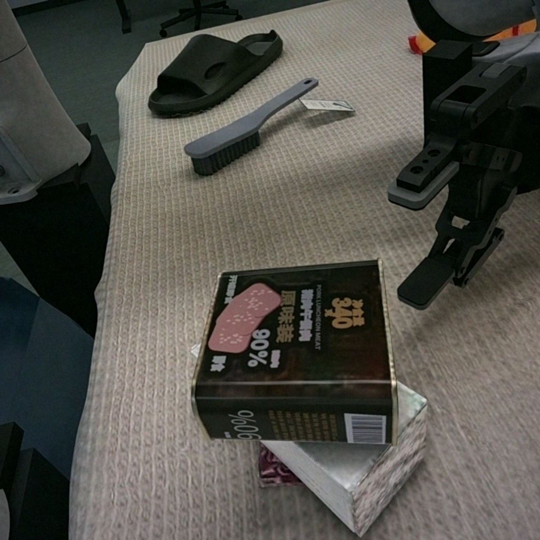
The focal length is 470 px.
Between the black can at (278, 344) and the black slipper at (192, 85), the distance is 62 cm.
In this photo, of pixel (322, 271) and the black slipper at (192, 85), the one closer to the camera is pixel (322, 271).
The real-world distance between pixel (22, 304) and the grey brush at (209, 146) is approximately 30 cm.
